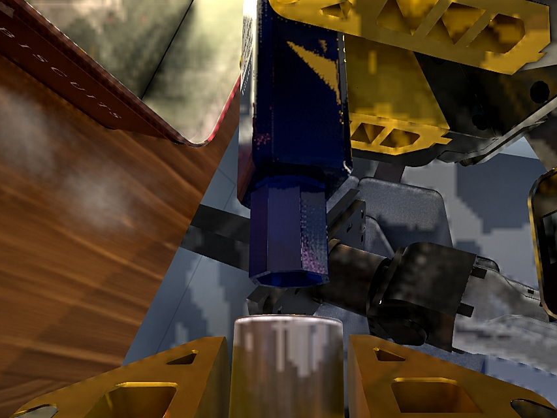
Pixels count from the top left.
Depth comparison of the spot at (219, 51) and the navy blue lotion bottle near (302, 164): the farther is the spot at (219, 51).
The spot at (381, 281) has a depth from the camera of 43.1 centimeters.
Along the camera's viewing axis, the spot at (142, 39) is 23.5 centimeters out.
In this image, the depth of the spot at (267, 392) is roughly 7.7 centimeters.
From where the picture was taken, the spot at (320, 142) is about 8.9 centimeters away.
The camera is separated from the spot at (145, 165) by 25.8 centimeters.
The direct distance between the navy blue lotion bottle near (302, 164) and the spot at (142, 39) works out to 18.3 centimeters.
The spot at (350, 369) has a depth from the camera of 8.7 centimeters.
